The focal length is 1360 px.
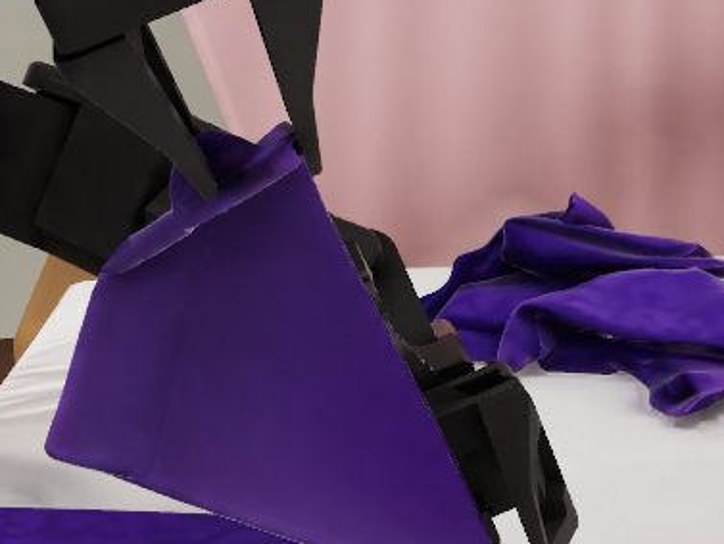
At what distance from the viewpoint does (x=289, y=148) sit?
1.273ft

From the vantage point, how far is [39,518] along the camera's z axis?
80.9 centimetres

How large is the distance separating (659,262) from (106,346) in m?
0.838

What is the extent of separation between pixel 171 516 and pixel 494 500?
11.56 inches

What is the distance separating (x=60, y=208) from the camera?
0.770 meters

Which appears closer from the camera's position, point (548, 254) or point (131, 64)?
point (131, 64)

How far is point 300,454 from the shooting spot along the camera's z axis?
1.537 ft

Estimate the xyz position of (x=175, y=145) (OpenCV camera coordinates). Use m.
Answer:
(-0.052, -0.035, 0.379)

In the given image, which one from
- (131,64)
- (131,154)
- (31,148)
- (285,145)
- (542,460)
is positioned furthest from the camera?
(31,148)

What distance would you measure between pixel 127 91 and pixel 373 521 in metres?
0.190

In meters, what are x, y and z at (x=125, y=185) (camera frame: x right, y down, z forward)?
(-0.130, -0.047, 0.744)

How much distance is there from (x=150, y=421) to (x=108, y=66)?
0.152 metres

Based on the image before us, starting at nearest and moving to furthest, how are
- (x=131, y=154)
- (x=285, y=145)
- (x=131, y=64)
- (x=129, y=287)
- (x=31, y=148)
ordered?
1. (x=131, y=64)
2. (x=285, y=145)
3. (x=129, y=287)
4. (x=131, y=154)
5. (x=31, y=148)

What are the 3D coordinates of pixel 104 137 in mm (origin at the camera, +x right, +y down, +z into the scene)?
(-145, -76, 763)

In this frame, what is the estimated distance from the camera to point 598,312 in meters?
1.100

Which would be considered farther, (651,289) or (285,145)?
(651,289)

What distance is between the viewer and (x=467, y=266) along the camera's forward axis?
1.222 meters

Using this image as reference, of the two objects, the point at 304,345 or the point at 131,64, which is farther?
the point at 304,345

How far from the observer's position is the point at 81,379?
1.483ft

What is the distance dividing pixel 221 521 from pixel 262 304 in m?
0.372

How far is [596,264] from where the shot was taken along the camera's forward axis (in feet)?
3.899

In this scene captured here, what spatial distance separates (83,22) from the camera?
34.2 cm

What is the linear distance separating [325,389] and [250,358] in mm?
28
